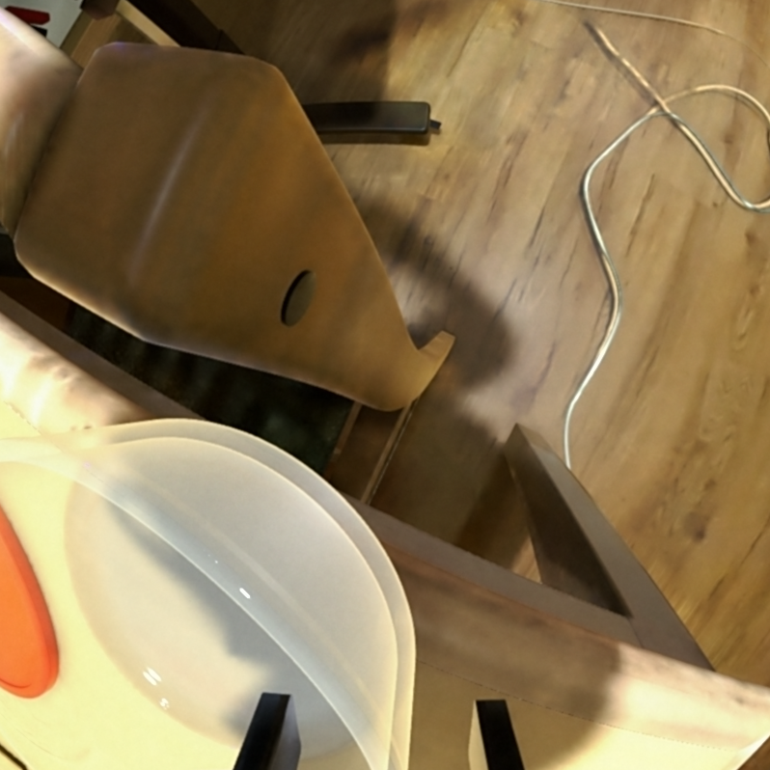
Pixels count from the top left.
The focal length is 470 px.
[INFO] the spot at pixel (215, 419) horizontal side vs hand: Left.
[INFO] lateral correction for the spot at pixel (464, 695): Right.
[INFO] tool-frame up/down offset to the spot at pixel (215, 419): Up: 0.005 meters.
[INFO] the spot at pixel (464, 695) camera range: 0.144 meters.
